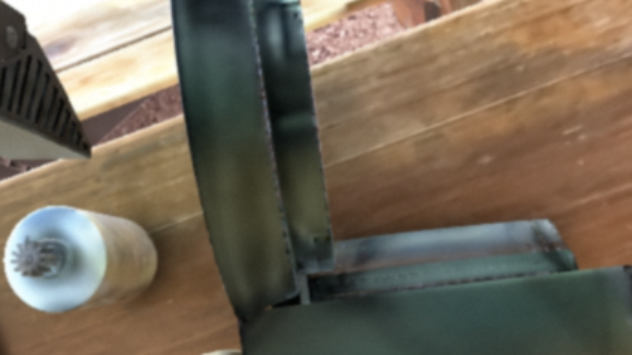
Lining the jaws up with the surface at (x=620, y=208) requires a translation of 8.2 inches to the right and 1.0 inches up.
The left-right offset of the surface at (x=490, y=23) with respect to the end effector is 6.2 inches to the right.
Looking down the gripper's axis, the fingertips are behind the surface at (x=490, y=23) by 2.4 inches.
